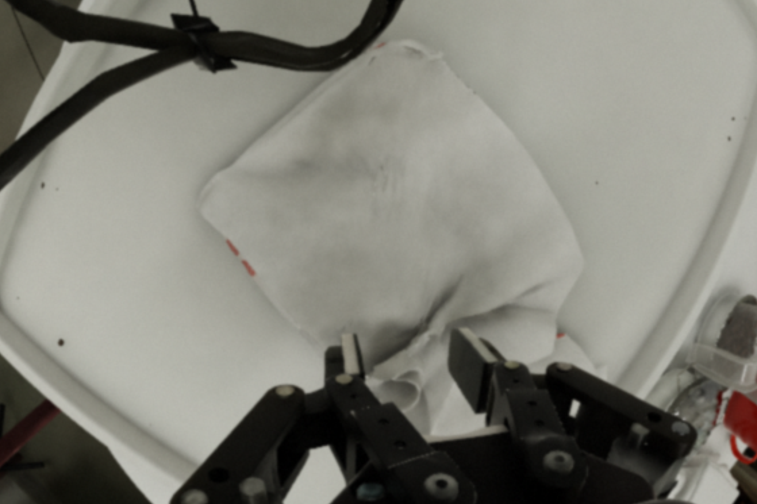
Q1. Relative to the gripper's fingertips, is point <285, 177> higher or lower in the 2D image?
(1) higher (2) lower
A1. 1

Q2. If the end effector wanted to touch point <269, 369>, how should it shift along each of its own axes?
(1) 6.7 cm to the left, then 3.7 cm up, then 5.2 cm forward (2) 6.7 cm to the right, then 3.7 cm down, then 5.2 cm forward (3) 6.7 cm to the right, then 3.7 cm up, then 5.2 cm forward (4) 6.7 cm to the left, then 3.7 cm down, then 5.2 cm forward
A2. 4

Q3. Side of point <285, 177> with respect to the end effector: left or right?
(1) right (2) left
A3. 2

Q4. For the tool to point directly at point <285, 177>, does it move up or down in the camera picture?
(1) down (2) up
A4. 2

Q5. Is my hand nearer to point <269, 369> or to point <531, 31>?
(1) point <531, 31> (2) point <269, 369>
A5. 2

